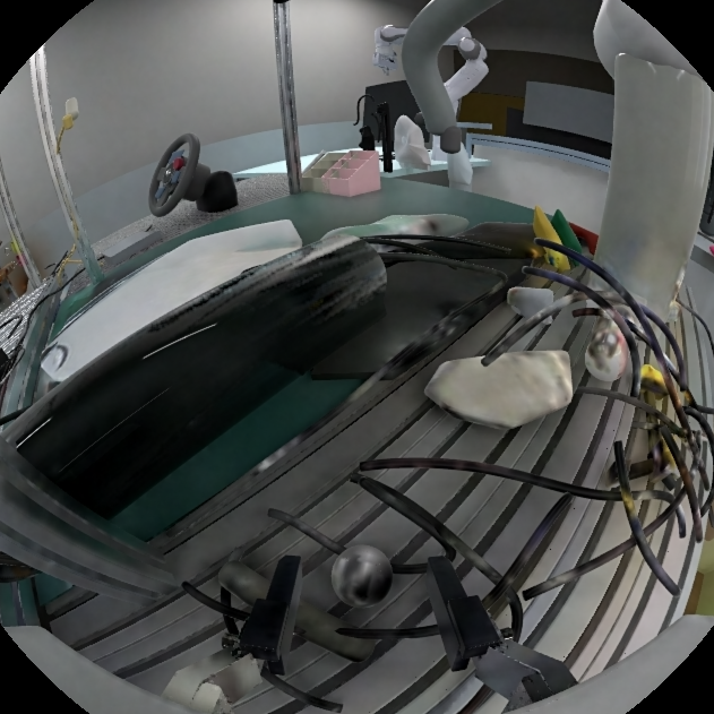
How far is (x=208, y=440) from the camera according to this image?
0.545 feet

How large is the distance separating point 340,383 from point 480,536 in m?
0.145

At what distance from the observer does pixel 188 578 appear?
0.414ft

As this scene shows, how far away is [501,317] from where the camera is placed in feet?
0.927

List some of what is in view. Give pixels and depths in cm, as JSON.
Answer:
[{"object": "off-white angular block", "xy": [499, 385], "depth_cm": 19.1}, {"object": "shiny grey ball", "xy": [368, 568], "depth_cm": 11.1}, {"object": "grey box", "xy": [137, 239], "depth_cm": 60.8}]

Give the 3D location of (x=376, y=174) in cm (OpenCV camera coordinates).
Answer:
(4.9, -46.4, 68.7)

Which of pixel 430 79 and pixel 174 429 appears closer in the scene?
pixel 174 429

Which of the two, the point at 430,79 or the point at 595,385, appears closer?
the point at 595,385

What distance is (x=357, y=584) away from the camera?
0.106 meters

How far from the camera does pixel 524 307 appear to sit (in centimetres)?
27.9

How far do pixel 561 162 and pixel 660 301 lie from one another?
1510mm

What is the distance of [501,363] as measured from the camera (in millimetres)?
206

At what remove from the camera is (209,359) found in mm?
138

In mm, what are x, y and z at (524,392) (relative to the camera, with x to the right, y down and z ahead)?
(113, 24, 185)

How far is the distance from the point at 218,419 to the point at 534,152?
5.683 ft

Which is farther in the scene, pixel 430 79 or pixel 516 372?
pixel 430 79

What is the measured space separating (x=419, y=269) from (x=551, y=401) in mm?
217

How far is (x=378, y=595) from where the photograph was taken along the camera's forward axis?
0.106 meters
